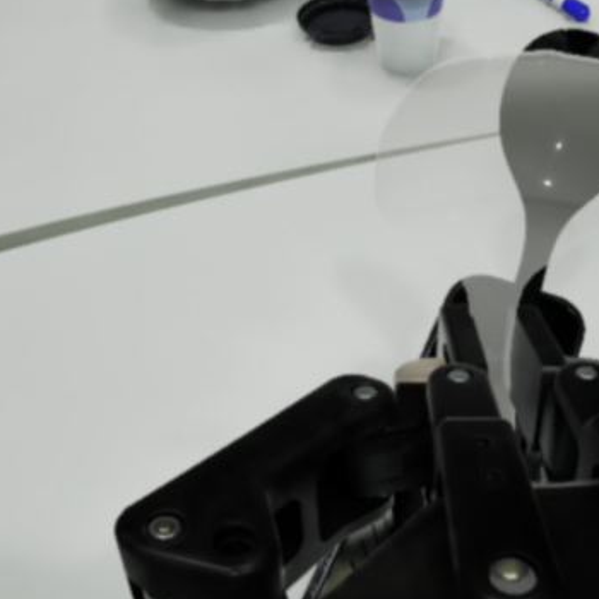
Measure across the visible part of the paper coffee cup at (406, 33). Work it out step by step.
Actual size ≈ 5.5 cm
Edges: (374, 34), (439, 32)
Apparent size = √((439 - 374)² + (34 - 32)²) = 65 px
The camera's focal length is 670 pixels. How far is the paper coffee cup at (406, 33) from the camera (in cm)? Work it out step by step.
Distance from the camera = focal length × actual size / apparent size = 670 × 5.5 / 65 = 56.7 cm
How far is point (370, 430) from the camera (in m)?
0.114
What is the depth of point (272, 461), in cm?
9.8
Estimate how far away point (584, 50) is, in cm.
25.4
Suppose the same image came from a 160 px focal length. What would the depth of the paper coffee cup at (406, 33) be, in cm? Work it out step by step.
Distance from the camera = focal length × actual size / apparent size = 160 × 5.5 / 65 = 13.5 cm
